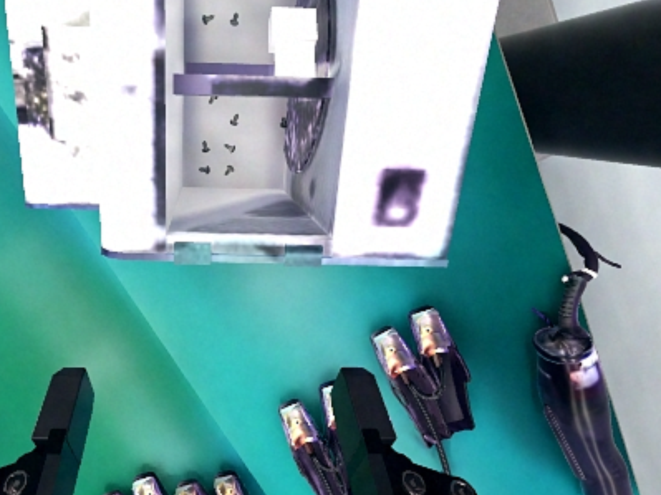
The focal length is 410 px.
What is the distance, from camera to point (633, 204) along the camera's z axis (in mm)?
1345

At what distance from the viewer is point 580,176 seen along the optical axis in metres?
1.27

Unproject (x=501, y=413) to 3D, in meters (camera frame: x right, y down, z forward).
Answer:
(0.127, 0.137, 0.403)

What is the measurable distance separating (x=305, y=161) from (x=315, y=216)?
0.03 meters

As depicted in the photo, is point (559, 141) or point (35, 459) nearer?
point (35, 459)

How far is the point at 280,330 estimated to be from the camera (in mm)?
321

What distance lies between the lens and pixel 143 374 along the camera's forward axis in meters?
0.30

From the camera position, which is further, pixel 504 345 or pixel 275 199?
pixel 504 345

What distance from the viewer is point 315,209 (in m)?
0.16

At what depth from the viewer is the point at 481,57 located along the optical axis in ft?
0.44

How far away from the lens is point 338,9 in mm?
136

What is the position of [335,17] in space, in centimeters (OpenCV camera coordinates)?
(-0.1, -7.7, 14.0)

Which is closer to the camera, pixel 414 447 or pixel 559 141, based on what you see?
pixel 414 447

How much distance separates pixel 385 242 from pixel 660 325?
162.4 centimetres

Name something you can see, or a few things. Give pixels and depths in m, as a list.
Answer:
- dark electric screwdriver (593, 444): 0.389 m
- screw feeder box (363, 65): 0.124 m

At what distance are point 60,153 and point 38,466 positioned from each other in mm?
140

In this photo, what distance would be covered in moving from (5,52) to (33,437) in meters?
0.25

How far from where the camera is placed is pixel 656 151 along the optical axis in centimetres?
36.9
